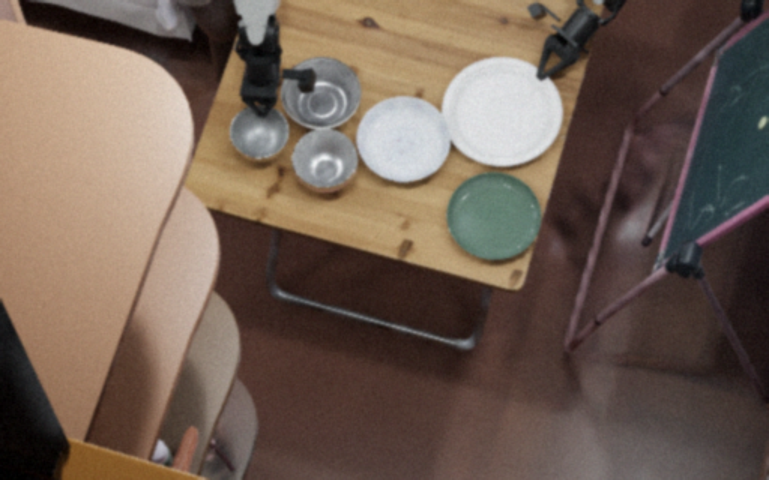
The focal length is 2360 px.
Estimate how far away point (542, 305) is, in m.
5.167
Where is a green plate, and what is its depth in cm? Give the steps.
Position in the image: (500, 222)
Edges: (446, 216), (540, 216)
Size in pixels = 540 - 446 = 94 px
Physical size ≈ 17.9 cm
Distance from the camera = focal length * physical size / size in pixels = 2360 * 17.9 / 94 = 449.4 cm
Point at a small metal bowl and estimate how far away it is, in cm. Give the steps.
Position in the image: (256, 138)
Edges: (230, 134), (287, 134)
Size in pixels = 287 - 230 = 57 px
Physical size ≈ 11.1 cm
Distance from the camera = focal length * physical size / size in pixels = 2360 * 11.1 / 57 = 459.6 cm
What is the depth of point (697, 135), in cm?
469.9
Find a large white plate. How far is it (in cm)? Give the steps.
Position in the image: (506, 114)
Edges: (449, 130), (558, 91)
Size in pixels = sqrt((558 - 449)^2 + (130 - 91)^2) = 116 px
Physical size ≈ 22.8 cm
Distance from the camera = focal length * physical size / size in pixels = 2360 * 22.8 / 116 = 463.9 cm
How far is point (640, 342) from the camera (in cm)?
513.0
